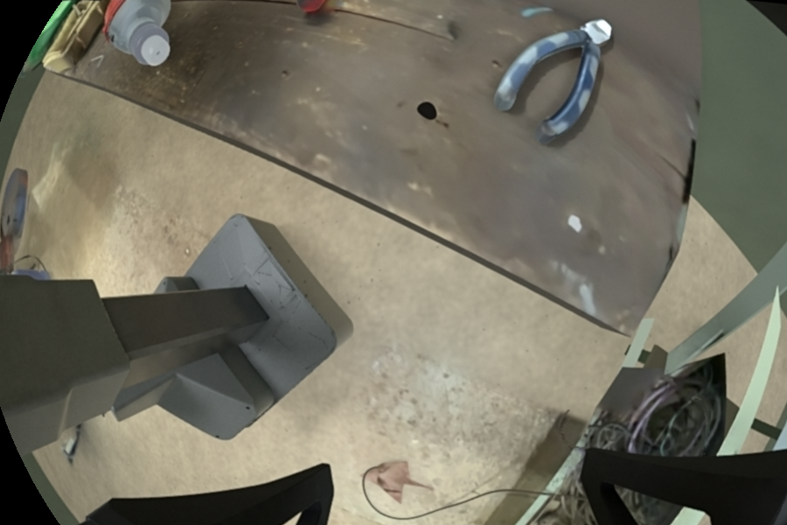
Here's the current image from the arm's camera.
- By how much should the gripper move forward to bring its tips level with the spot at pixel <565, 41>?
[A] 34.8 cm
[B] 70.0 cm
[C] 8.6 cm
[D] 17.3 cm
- [C]
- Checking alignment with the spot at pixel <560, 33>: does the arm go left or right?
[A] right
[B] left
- [A]
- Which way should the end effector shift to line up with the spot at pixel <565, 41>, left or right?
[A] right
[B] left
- [A]
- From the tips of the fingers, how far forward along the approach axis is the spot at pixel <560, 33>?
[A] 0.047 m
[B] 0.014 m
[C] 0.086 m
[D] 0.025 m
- [C]
